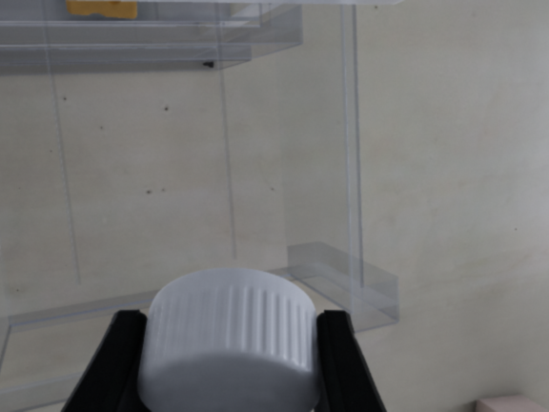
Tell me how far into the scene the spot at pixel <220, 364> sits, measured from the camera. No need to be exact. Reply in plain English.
The camera sees the spot at pixel <220, 364> at a depth of 9 centimeters.
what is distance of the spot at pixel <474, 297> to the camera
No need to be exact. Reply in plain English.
The camera sees the spot at pixel <474, 297> at a depth of 52 centimeters.
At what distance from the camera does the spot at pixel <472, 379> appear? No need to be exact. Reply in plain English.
Judging by eye, the spot at pixel <472, 379> is 53 centimeters from the camera.
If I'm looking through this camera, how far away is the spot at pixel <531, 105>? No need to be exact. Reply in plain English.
The depth of the spot at pixel <531, 105> is 51 centimeters.
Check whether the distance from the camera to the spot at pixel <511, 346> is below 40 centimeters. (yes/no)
No
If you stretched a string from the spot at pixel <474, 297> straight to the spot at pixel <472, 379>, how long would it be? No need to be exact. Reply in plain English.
In the real scene, the spot at pixel <474, 297> and the spot at pixel <472, 379> are separated by 9 centimeters, point to point.
